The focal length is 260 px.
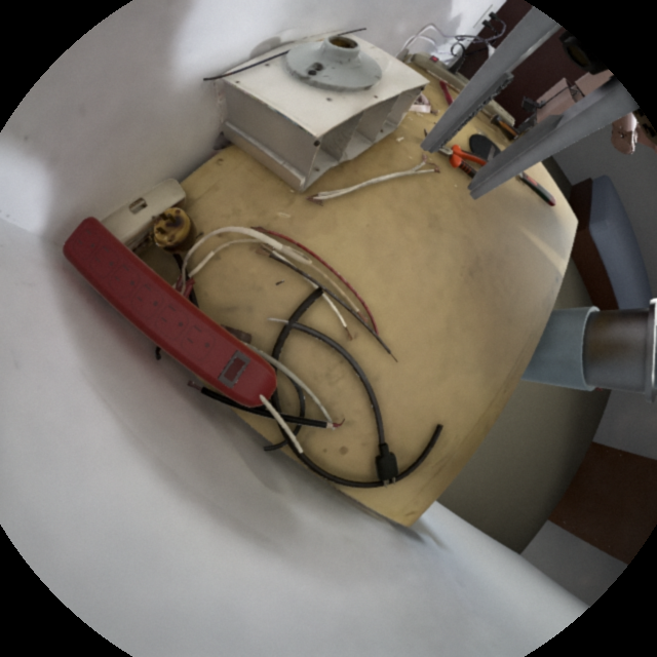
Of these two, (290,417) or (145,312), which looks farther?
(290,417)

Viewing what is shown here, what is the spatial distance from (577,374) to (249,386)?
564 millimetres

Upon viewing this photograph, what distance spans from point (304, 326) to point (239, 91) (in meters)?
0.279

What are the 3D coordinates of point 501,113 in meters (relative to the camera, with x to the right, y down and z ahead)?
(0.378, -0.470, 0.348)

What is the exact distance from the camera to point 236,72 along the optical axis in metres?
0.174

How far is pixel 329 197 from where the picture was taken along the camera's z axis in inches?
11.89

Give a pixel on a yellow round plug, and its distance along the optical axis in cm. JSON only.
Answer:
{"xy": [170, 225], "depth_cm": 23.3}

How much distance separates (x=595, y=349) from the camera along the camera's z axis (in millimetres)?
300

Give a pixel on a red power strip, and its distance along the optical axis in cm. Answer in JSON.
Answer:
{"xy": [220, 369], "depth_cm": 22.6}

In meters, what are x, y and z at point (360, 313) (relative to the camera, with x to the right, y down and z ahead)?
(0.038, -0.018, 0.309)

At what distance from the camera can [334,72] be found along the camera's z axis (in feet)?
0.595

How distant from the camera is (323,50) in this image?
0.544 ft

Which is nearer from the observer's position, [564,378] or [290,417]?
[290,417]

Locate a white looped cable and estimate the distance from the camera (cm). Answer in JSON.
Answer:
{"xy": [276, 244], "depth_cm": 23.5}

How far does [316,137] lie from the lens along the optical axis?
193 millimetres

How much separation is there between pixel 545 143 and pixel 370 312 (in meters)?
0.263

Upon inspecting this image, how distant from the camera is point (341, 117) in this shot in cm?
19.8

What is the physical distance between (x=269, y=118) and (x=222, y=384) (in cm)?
27.5

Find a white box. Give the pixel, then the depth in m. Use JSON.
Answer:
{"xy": [303, 90], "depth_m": 0.191}

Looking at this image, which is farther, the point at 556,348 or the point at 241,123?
the point at 556,348

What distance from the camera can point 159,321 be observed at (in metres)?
0.202

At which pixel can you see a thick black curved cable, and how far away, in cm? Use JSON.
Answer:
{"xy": [290, 441], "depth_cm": 28.4}

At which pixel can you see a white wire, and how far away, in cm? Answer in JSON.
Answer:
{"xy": [339, 193], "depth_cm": 30.4}
